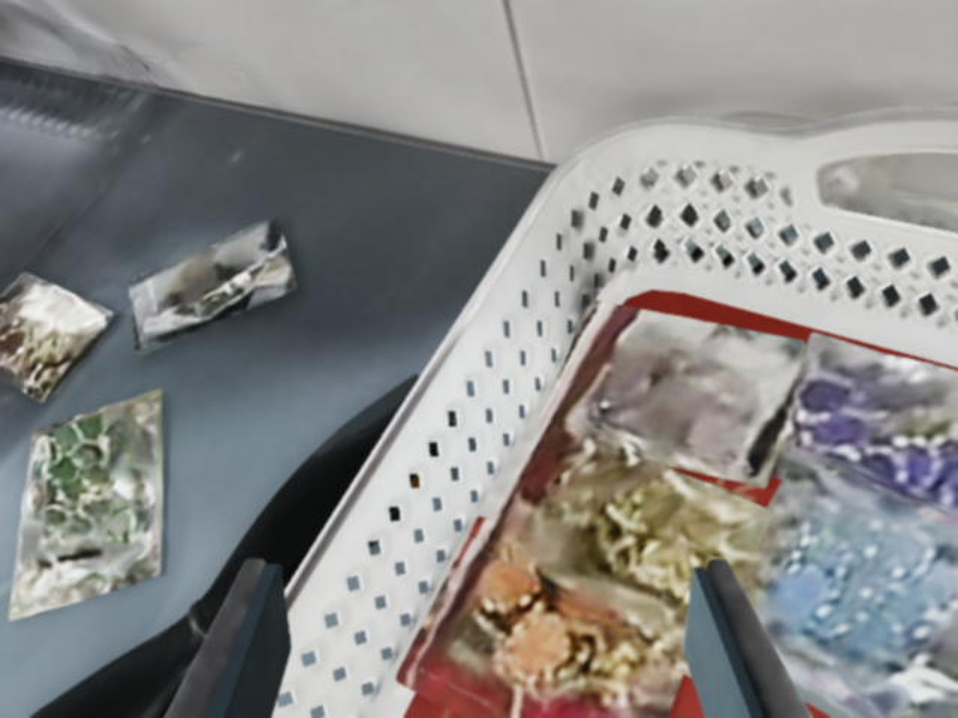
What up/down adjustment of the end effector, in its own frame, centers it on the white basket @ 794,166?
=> Target offset 5.9 centimetres up.
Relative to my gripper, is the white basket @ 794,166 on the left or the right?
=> Confirmed: right.
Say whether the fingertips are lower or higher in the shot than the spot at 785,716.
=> In the shot, the fingertips appear higher than the spot at 785,716.
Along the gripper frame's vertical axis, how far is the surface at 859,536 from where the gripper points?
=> It's 3.8 centimetres down.
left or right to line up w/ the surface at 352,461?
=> That's left.
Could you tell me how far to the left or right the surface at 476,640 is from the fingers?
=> From here, 0.2 centimetres left.
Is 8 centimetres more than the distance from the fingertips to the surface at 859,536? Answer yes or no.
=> No
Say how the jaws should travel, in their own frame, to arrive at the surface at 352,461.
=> You'd move 4.8 centimetres left, 4.7 centimetres down and 13.0 centimetres forward.
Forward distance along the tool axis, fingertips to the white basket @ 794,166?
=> 14.1 centimetres along the approach axis.
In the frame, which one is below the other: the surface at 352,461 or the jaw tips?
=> In the frame, the jaw tips are below the surface at 352,461.
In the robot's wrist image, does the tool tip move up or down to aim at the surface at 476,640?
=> Nudge it down.
